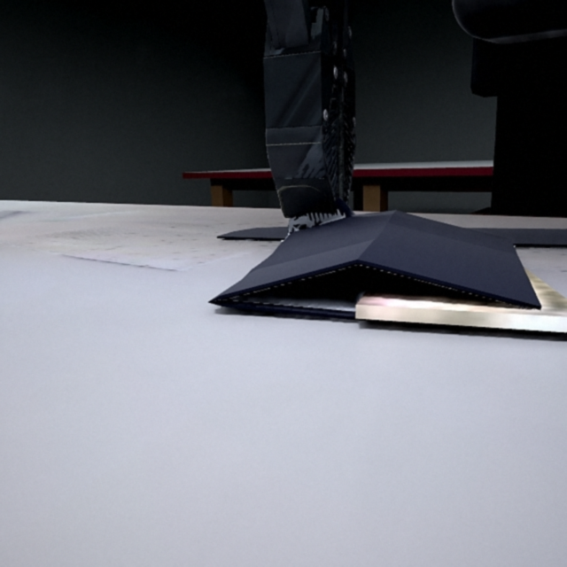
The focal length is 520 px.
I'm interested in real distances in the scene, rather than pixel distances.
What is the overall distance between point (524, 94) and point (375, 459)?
2.037ft

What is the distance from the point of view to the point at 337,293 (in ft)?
0.563

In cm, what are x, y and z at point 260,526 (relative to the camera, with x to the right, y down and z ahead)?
(-0.3, 3.2, 6.9)

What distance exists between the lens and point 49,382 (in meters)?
0.118

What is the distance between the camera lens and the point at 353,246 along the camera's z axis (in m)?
0.175

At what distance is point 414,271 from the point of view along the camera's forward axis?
0.145 meters

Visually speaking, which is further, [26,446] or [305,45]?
[305,45]

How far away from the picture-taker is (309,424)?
9.5 centimetres

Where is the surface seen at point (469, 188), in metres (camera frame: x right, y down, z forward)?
(0.734, -0.377, 2.075)

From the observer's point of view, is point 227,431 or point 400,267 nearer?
point 227,431

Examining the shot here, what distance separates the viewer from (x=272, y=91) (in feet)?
0.724

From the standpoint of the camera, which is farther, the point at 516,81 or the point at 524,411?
the point at 516,81

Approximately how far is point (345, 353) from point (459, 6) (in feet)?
1.541

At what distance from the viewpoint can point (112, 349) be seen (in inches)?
5.41

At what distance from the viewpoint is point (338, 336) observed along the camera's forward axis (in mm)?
142

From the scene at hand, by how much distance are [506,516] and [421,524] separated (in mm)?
12

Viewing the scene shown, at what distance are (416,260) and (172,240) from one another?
20.5 cm
